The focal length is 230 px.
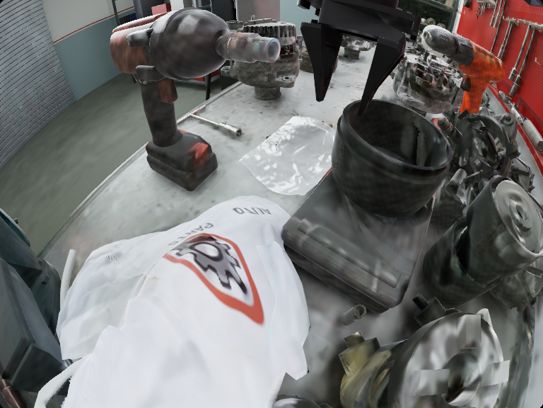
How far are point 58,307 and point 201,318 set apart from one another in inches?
9.80

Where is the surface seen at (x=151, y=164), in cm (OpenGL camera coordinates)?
(-17.1, 5.6, -29.9)

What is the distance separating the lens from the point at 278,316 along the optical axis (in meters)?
0.136

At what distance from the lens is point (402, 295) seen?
0.518ft

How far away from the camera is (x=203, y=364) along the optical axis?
3.43 inches

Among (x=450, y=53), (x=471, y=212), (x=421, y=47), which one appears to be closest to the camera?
(x=471, y=212)

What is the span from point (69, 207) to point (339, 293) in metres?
1.957

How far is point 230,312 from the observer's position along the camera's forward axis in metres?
0.106

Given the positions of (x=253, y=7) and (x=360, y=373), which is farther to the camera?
(x=253, y=7)

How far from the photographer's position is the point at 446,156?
172mm

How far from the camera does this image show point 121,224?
0.855 feet

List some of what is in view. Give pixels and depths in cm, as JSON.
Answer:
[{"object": "clear plastic bag", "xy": [298, 163], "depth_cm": 31.7}, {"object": "dark ring", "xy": [392, 120], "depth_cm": 23.3}, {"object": "white plastic bag", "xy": [162, 329], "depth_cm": 8.5}, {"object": "dark tool case", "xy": [322, 243], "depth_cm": 18.8}, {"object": "yellowish metal component", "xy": [361, 350], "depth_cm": 14.5}]

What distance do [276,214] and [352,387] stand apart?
170 mm

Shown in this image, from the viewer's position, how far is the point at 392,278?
0.539 feet

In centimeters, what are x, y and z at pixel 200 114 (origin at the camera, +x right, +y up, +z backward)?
(-13.8, 17.4, -41.6)

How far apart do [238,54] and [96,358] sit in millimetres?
186

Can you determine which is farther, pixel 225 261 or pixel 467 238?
pixel 467 238

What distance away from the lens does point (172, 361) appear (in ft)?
0.265
